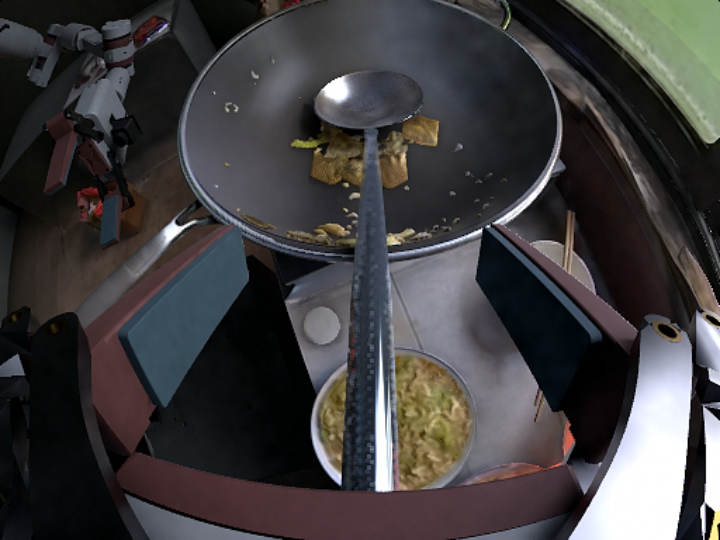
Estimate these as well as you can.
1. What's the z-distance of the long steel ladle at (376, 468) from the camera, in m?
0.081m
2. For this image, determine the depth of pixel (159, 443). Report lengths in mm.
655mm
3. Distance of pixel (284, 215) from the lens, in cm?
27.4cm
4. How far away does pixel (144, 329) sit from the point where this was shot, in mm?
47mm
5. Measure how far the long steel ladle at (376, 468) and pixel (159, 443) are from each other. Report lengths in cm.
92.2cm
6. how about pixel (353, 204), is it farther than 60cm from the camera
no
